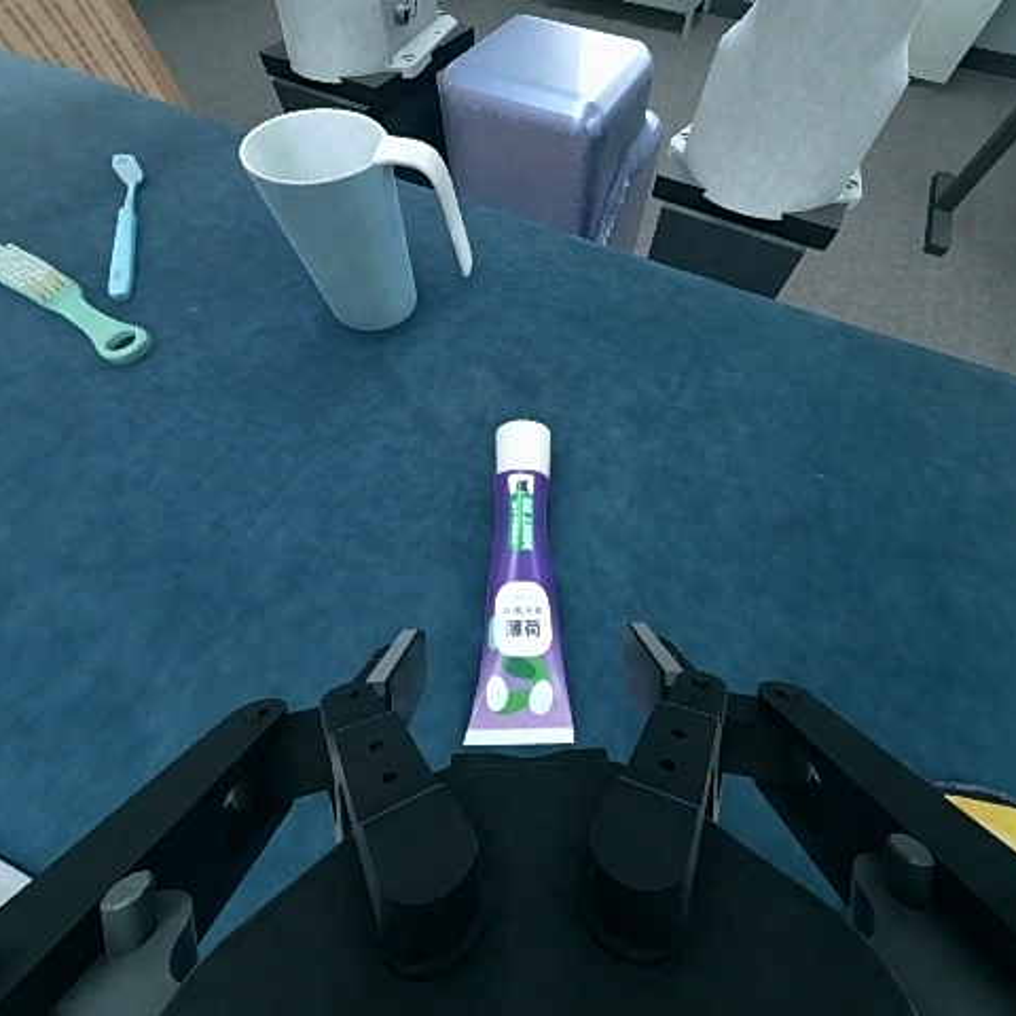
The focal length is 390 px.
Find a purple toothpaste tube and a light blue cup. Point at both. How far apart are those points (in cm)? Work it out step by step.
Purple toothpaste tube: at (519, 640), depth ≈ 19.1 cm
Light blue cup: at (337, 166), depth ≈ 26.2 cm
Offset in the image plane ≈ 31.7 cm
Depth offset = 26.2 − 19.1 = 7.1 cm
Straight-line distance = √(offset in the image plane² + depth offset²) = √(31.7² + 7.1²) = 32.5 cm
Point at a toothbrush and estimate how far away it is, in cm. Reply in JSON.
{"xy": [134, 172], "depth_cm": 36.4}
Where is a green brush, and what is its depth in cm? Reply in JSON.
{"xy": [56, 297], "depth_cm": 29.9}
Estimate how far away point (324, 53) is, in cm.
42.8
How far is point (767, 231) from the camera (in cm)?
36.9
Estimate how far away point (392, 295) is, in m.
0.28
